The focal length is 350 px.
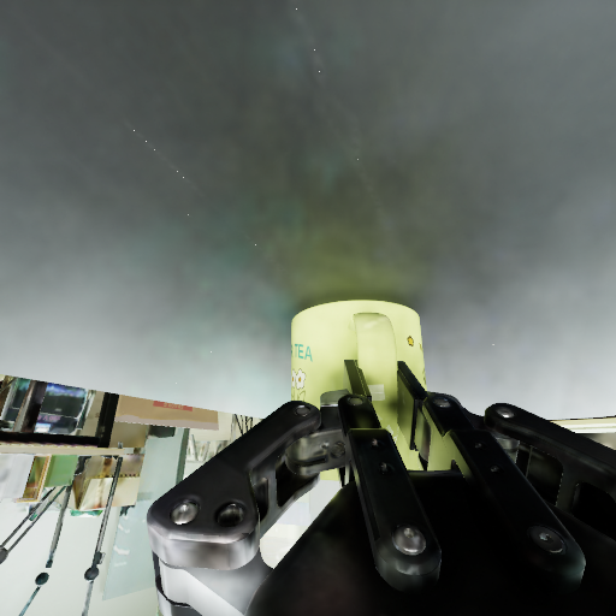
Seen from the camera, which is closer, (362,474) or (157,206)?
(362,474)

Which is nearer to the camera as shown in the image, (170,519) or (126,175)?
(170,519)

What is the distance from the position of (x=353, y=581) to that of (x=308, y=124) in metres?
0.111

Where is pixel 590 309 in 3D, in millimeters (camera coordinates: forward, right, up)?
(231, 186, -1)

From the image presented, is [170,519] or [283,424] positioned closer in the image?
[170,519]

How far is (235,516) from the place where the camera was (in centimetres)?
7.8

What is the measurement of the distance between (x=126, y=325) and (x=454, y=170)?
0.231 meters

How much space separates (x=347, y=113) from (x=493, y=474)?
10.1 cm

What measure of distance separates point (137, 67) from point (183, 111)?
1.4 centimetres

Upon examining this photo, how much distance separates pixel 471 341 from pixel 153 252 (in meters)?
0.248

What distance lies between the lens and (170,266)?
177mm

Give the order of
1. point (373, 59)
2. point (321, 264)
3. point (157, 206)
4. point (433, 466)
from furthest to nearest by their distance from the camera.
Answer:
point (321, 264)
point (157, 206)
point (433, 466)
point (373, 59)

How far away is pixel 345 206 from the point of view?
0.448ft

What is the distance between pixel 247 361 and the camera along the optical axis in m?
0.342

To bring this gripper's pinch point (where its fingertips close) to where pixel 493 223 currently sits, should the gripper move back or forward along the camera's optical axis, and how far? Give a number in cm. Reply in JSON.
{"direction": "back", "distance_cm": 2.0}

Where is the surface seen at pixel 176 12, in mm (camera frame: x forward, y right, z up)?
(78, -29, 66)

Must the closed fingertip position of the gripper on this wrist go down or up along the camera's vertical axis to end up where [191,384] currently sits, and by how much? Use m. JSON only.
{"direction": "down", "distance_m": 0.062}

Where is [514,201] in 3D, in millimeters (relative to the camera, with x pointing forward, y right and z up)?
(135, 79, 41)

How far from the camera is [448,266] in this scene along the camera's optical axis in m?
0.179

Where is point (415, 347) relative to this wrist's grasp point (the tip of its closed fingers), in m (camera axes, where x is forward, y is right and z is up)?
(0.039, 0.032, 0.011)

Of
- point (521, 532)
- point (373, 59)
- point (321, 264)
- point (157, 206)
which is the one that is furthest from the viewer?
point (321, 264)

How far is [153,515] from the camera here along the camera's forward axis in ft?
0.242

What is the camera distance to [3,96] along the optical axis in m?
0.095

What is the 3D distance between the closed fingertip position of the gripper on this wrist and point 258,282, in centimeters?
8.1

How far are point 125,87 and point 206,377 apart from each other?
34.6cm

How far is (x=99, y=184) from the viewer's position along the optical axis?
125 millimetres

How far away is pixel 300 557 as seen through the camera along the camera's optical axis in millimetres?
67
